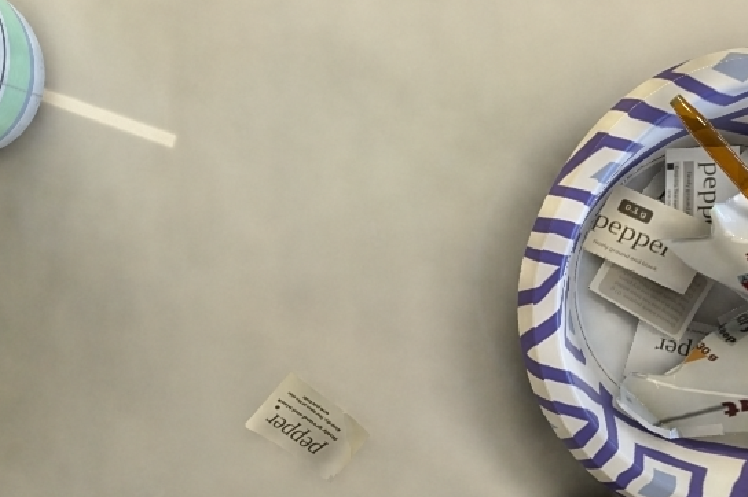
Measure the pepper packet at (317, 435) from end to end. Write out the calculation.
Actual size: about 3.8 cm
Opposite edges: (268, 399), (349, 459)
Size in the image = sqrt((349 - 268)^2 + (459 - 399)^2) = 101 px
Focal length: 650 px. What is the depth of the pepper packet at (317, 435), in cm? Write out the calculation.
Depth = focal length * actual size / size in the image = 650 * 3.8 / 101 = 24.5 cm
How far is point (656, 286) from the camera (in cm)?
22.7
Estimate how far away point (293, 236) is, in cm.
23.4
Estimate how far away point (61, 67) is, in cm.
22.9
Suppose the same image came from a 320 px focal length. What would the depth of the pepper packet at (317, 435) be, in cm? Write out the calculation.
Depth = focal length * actual size / size in the image = 320 * 3.8 / 101 = 12.0 cm
